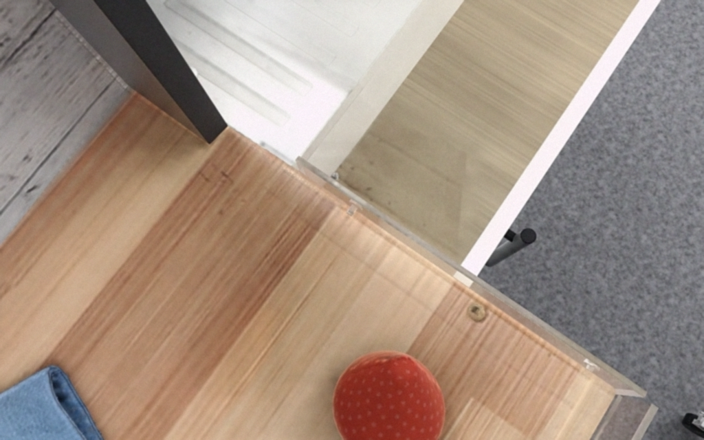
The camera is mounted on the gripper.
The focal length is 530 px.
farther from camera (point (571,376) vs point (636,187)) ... point (636,187)
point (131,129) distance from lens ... 24.8 cm
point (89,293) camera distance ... 23.1 cm
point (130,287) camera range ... 23.1 cm
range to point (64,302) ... 23.0 cm
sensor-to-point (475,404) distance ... 21.7 cm
